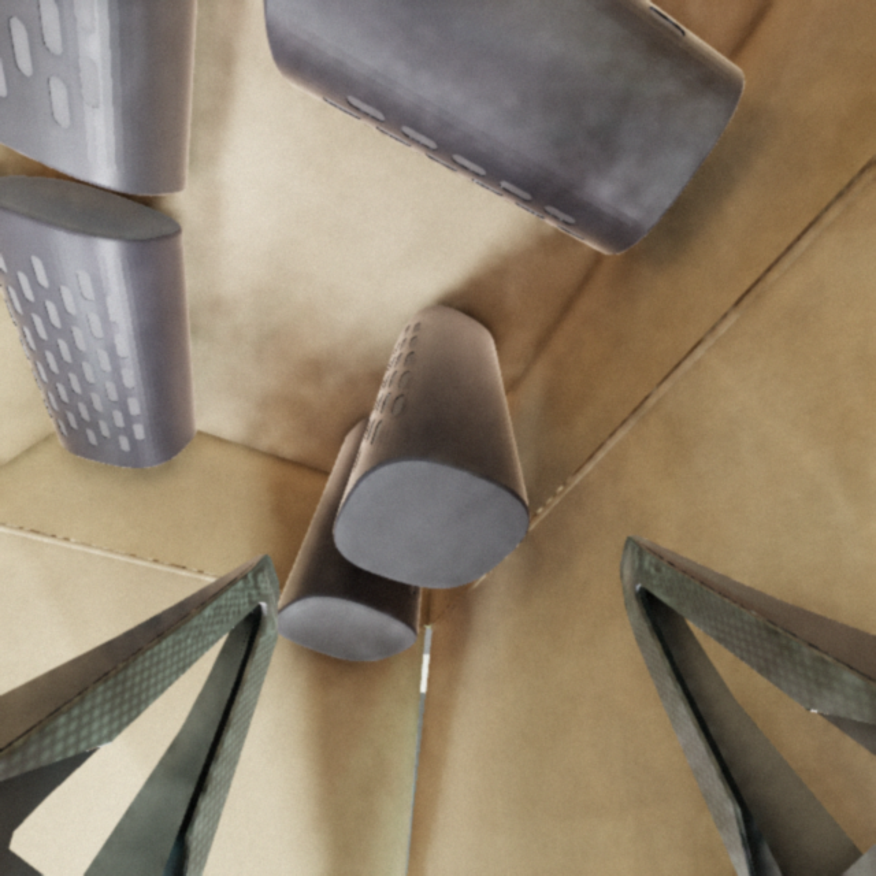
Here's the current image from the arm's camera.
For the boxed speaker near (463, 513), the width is 0.086 m.
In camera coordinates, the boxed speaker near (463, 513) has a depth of 0.166 m.
